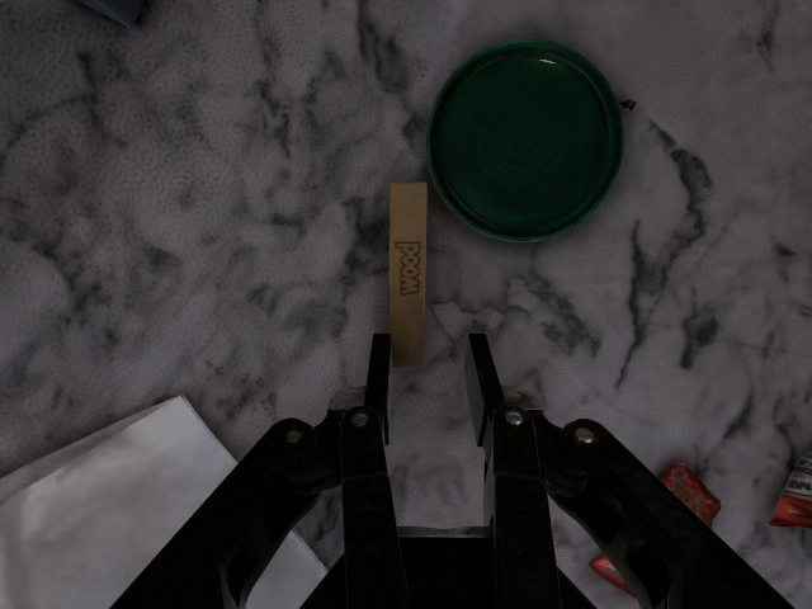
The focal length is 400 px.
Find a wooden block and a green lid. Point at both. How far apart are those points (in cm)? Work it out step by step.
Wooden block: pixel (409, 302), depth: about 16.0 cm
Green lid: pixel (542, 122), depth: about 17.5 cm
Gap across the image: about 9.9 cm
Depth gap = 17.5 - 16.0 = 1.5 cm
Total distance = sqrt(gap across the image^2 + depth gap^2) = sqrt(9.9^2 + 1.5^2) = 10.0 cm
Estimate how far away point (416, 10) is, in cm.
17.8
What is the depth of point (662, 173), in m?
0.182
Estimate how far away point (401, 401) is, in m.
0.190
